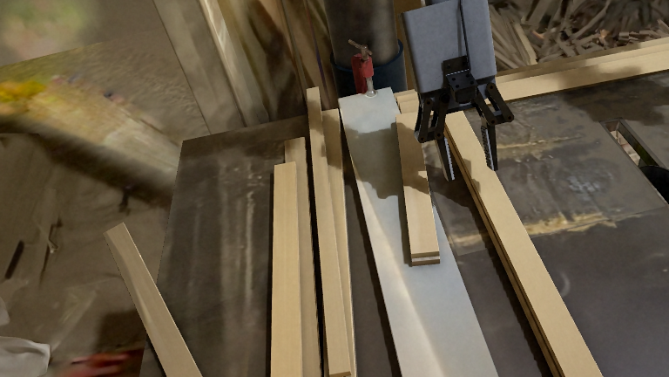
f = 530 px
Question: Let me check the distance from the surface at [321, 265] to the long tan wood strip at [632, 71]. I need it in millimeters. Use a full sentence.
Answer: The actual distance between the surface at [321, 265] and the long tan wood strip at [632, 71] is close to 594 millimetres.

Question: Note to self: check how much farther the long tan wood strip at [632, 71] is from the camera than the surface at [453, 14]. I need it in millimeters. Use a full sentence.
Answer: The additional distance from the camera to the long tan wood strip at [632, 71], beyond the surface at [453, 14], is 249 millimetres.

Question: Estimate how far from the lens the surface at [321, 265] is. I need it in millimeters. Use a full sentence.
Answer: From the look of it, the surface at [321, 265] is 649 millimetres from the camera.

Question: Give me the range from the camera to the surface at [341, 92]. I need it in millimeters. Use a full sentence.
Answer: The surface at [341, 92] has a depth from the camera of 1119 millimetres.

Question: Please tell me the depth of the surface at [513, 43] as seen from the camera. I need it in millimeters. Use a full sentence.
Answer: The surface at [513, 43] lies at roughly 2280 millimetres from the camera.

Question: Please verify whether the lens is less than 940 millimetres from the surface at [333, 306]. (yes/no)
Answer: yes

